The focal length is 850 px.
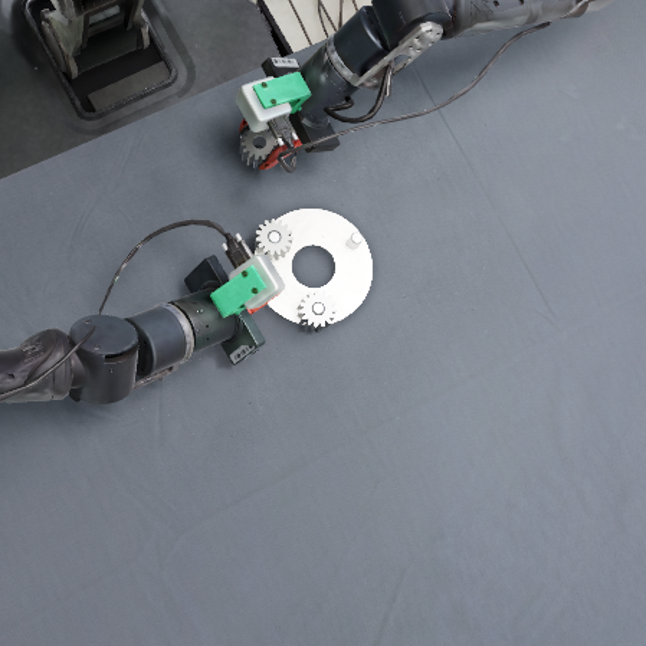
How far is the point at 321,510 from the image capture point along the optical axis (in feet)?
3.054

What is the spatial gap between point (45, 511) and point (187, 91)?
968 millimetres

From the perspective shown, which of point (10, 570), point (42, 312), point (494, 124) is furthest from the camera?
point (494, 124)

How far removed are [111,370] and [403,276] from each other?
1.261 feet

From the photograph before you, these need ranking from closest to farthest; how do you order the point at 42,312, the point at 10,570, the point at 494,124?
the point at 10,570, the point at 42,312, the point at 494,124

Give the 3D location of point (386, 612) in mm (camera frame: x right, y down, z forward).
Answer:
(69, 316, 920)

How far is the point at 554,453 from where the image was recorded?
0.984 m

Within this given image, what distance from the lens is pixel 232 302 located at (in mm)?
840

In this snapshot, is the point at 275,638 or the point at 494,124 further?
the point at 494,124

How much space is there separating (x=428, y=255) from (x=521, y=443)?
0.801ft

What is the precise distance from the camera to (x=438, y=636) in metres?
0.923

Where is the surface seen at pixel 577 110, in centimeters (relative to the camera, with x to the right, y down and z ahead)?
(31.5, -26.3, 107.5)

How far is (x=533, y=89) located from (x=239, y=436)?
0.559 m

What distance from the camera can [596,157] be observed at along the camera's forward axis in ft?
3.497

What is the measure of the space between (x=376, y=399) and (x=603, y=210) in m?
0.370

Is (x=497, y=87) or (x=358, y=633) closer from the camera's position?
(x=358, y=633)

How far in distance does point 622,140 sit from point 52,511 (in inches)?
31.70

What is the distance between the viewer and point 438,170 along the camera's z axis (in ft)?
3.380

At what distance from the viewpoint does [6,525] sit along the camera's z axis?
34.55 inches

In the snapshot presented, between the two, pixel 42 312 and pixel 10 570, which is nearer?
pixel 10 570

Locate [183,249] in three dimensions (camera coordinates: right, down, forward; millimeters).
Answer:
(-158, -83, 964)

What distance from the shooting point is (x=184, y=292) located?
0.955 metres

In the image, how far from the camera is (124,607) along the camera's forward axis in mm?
879
